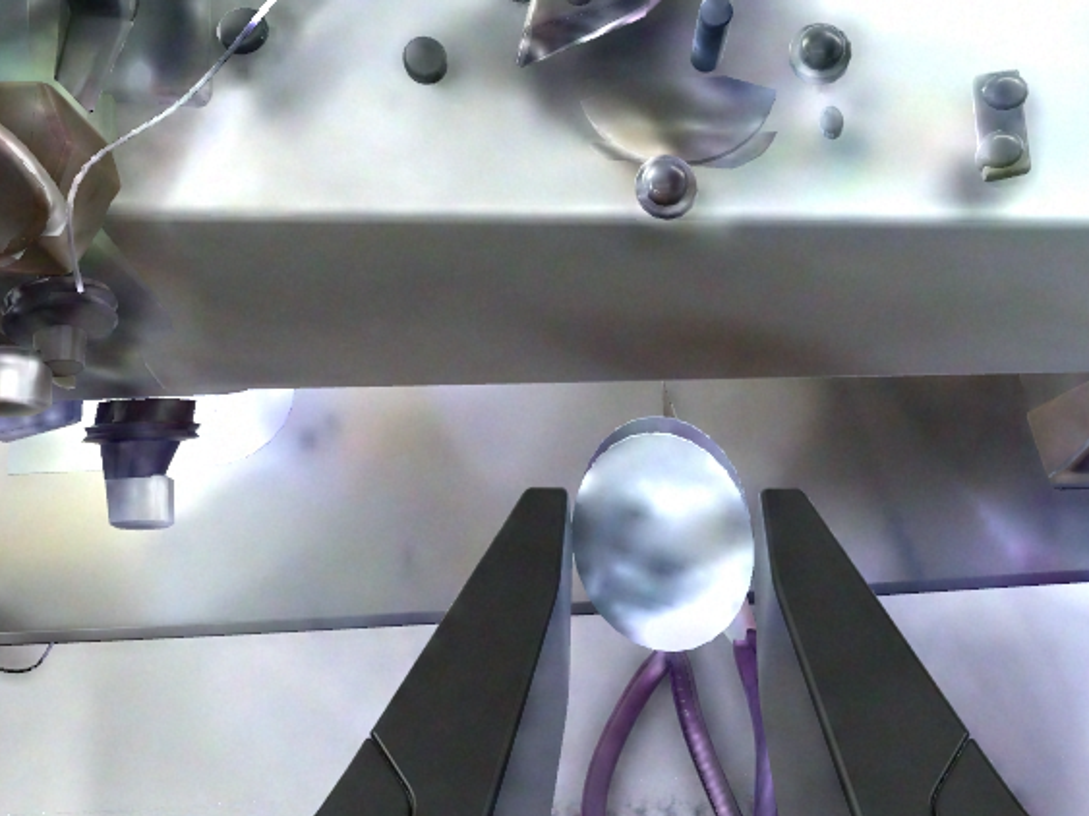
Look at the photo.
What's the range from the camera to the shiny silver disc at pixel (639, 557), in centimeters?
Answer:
That's 12.3cm.
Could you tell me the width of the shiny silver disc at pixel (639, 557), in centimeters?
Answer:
Maybe 1.7cm.
